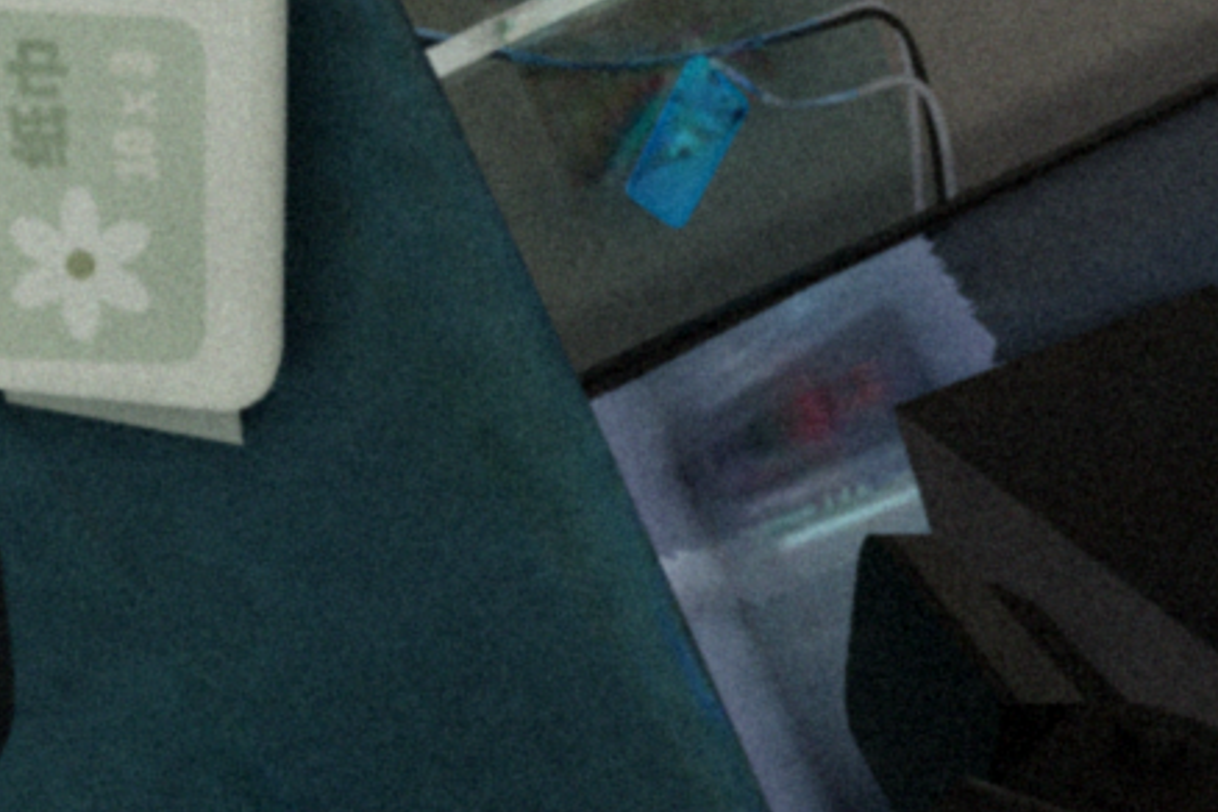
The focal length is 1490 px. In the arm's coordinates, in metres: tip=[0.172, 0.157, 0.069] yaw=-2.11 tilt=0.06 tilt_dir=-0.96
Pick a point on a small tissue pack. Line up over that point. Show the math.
Small tissue pack: at (57, 304)
Going straight down, the gripper lands at: (408, 350)
Offset right in the image ≈ -0.059 m
Offset up in the image ≈ 0.013 m
Image right, in the arm's axes = (cos(yaw), sin(yaw)) = (cos(-2.11), sin(-2.11)) = (-0.513, -0.858)
Image up, in the arm's axes = (-sin(yaw), cos(yaw)) = (0.858, -0.513)
Move = offset right × image right + offset up × image up = -0.059 × (-0.513, -0.858) + 0.013 × (0.858, -0.513) = (0.041, 0.044) m
Goal = tip + move = (0.172, 0.157) + (0.041, 0.044) = (0.213, 0.201) m
Length of the move = √(0.041² + 0.044²) = 0.060 m
Lined up to begin with (within 0.02 m)? 0.060 ≥ 0.02, so no
